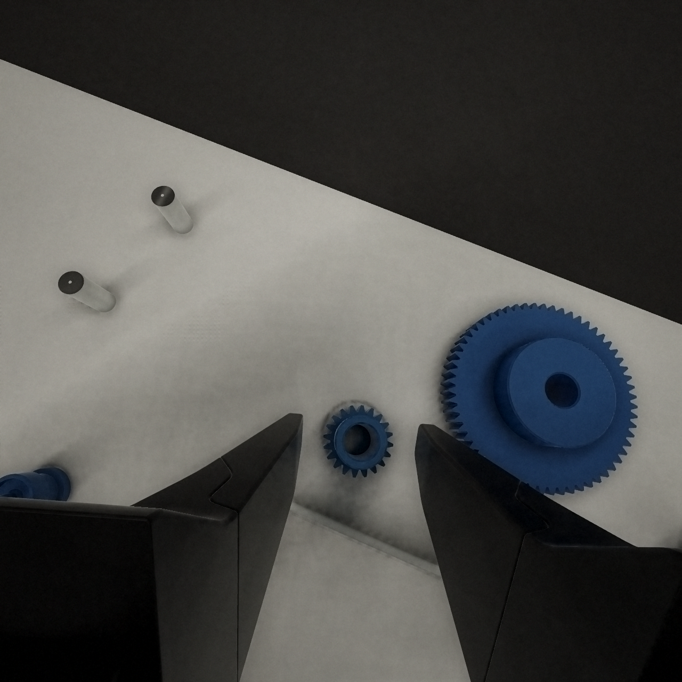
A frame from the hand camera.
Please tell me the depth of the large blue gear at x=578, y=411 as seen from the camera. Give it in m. 0.113 m
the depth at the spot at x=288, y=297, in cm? 13.9 cm
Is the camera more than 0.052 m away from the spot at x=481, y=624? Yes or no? Yes
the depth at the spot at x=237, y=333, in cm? 13.6 cm
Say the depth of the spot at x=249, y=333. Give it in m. 0.136 m
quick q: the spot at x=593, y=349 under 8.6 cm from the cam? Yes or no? No
